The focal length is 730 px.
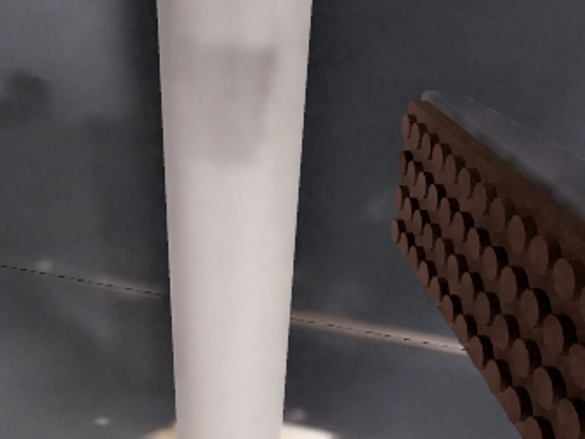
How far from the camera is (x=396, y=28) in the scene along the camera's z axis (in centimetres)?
14.2

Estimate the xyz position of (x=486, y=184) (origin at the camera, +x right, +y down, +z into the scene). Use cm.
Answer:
(1.8, -0.3, 7.1)

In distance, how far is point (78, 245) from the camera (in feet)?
0.564

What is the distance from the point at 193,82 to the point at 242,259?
0.037 m

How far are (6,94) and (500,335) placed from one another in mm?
117

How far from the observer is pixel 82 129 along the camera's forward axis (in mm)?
153

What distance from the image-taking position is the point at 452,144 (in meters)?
0.081

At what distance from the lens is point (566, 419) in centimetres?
5.8

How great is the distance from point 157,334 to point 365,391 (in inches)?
2.28

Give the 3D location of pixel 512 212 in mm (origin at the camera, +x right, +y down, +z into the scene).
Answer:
(19, -1, 67)

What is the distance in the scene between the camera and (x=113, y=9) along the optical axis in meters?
0.138

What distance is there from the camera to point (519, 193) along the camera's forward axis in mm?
66

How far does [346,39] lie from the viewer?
0.470 feet

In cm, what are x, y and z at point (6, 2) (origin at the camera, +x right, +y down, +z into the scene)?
(-5.6, -4.3, 13.6)

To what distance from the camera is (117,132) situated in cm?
15.4
